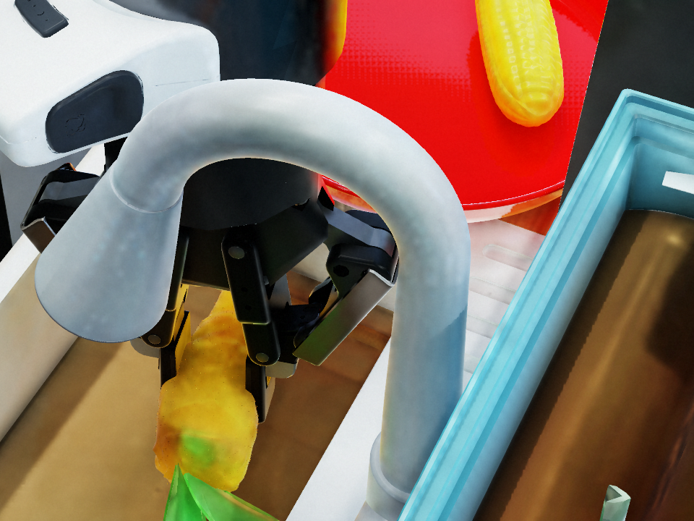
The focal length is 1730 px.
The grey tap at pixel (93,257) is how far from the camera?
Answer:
The depth is 0.474 meters.
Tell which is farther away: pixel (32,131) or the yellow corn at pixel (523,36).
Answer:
The yellow corn at pixel (523,36), by depth.
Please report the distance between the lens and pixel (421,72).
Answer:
0.741 meters.
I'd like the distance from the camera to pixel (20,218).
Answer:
Roughly 1.440 meters.
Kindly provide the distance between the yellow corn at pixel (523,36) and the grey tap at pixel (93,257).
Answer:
The distance is about 0.292 meters.
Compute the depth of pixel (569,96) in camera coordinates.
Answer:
Maybe 0.736 meters.
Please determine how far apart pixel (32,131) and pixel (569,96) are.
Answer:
Roughly 0.300 meters in a straight line.
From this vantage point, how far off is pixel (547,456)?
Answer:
I'd estimate 0.453 meters.
